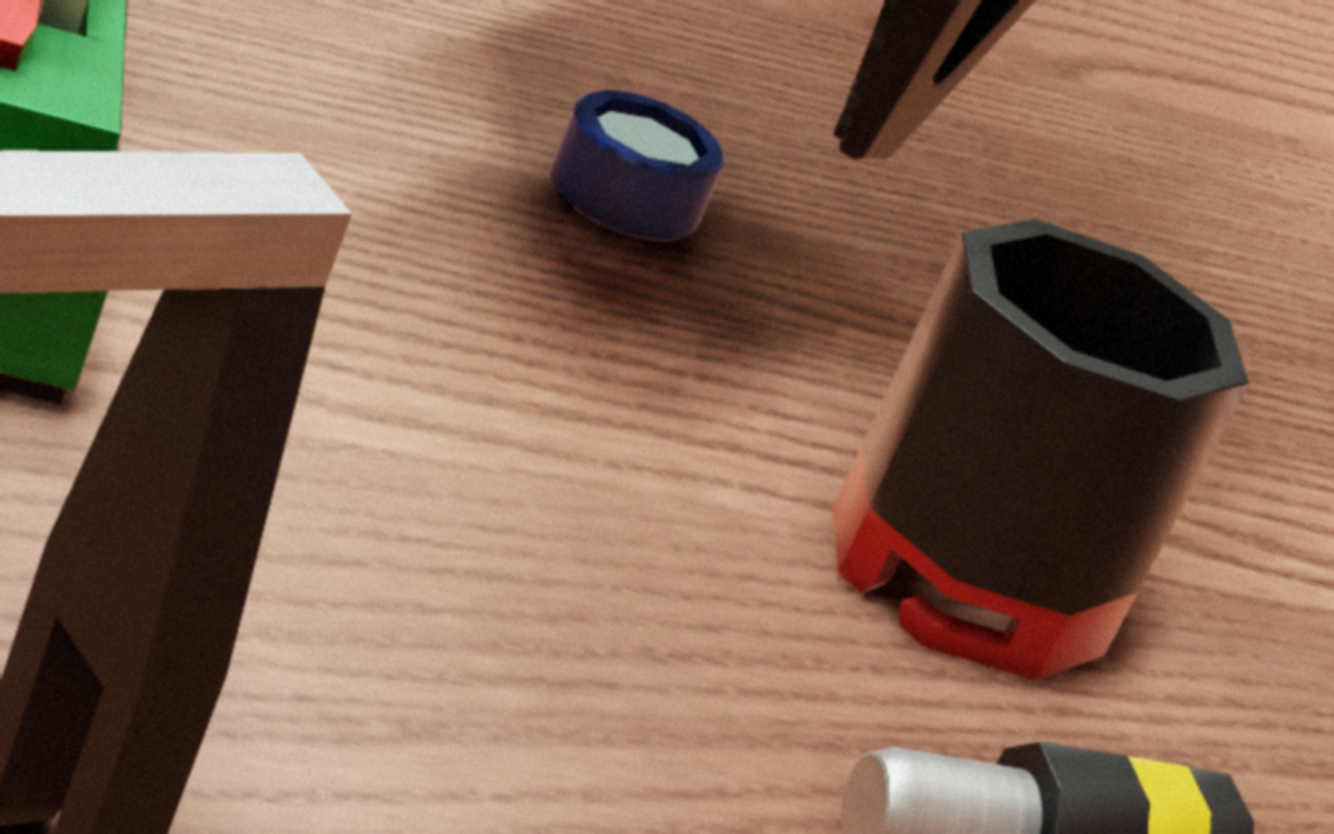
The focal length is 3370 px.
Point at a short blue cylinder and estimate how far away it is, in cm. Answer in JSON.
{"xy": [645, 143], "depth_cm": 50.3}
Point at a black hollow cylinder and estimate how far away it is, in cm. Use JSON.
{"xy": [996, 409], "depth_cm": 41.8}
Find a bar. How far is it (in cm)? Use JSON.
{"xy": [195, 428], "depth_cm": 30.2}
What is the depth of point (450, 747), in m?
0.38
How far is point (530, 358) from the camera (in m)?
0.46
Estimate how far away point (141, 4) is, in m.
0.51
